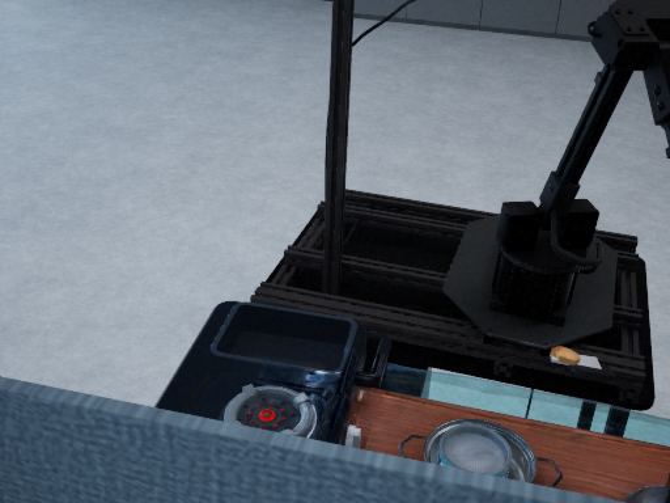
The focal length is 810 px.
Looking through the camera, pixel [568, 469] is about 762 mm away.
In the comparison between pixel [101, 469] and pixel [599, 236], the closer to the camera is pixel [101, 469].
Of pixel [41, 474] and pixel [185, 391], the one in front from the camera's view is pixel [41, 474].
The z-distance from the camera to pixel [408, 347] is 972 mm.
Judging by eye, pixel [395, 301] is 1058 mm from the camera.
Measured point to point, pixel [599, 236] and pixel [41, 474] are 941 mm apart.
Going straight from pixel [395, 301] to pixel [408, 347] covers 100 mm.
